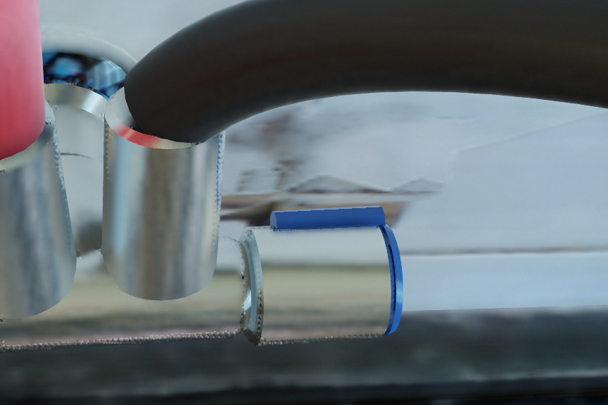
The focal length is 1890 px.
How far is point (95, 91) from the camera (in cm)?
40.4
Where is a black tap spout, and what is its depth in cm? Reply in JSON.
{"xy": [504, 16], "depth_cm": 32.0}
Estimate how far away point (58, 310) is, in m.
0.371
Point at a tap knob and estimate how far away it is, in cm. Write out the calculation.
Position in the image: (353, 250)
Opposite edges: (318, 208), (325, 341)
Size in pixels = sqrt((325 - 318)**2 + (341 - 208)**2) = 133 px
Physical size ~ 2.7 cm
Distance from the camera = focal length * physical size / size in pixels = 1890 * 2.7 / 133 = 38.4 cm
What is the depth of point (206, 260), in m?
0.373
